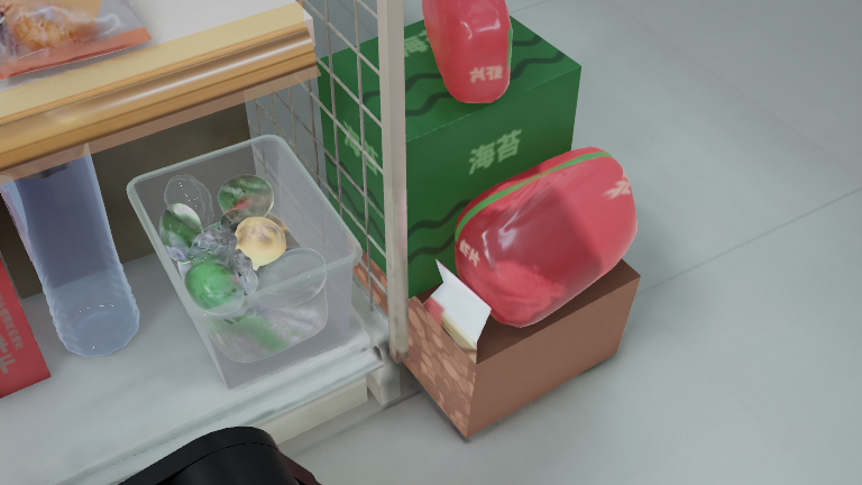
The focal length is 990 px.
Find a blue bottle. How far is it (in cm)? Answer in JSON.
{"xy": [52, 197], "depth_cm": 80.5}
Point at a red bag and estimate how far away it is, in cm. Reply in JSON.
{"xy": [571, 222], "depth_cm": 94.3}
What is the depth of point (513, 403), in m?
1.04
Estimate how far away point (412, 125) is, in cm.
86.7
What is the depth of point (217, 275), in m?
0.87
